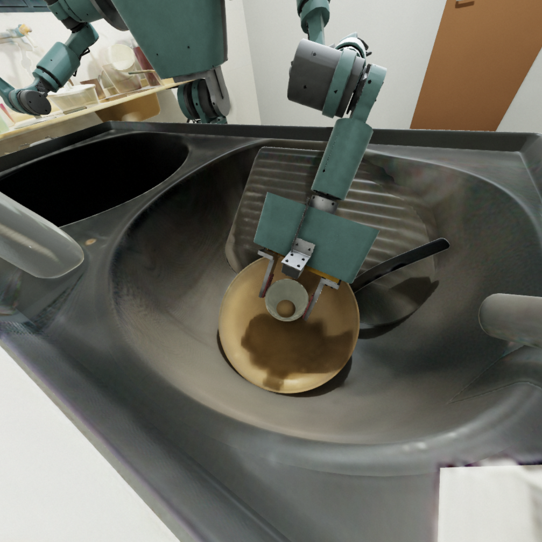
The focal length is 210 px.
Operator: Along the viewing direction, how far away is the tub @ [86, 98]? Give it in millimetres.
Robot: 1077
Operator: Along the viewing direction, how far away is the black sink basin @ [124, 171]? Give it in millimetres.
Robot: 692
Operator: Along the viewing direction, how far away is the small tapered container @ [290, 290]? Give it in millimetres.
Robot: 366
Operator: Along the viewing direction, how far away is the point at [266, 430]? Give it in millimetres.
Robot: 136
